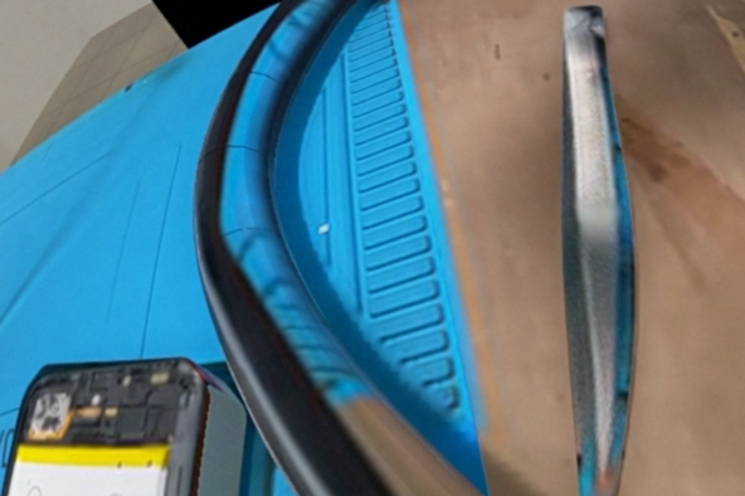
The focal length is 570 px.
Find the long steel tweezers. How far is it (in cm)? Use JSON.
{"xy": [598, 382], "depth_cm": 9.8}
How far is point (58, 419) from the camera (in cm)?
12.6
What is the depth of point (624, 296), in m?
0.104
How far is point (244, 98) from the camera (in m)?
0.157
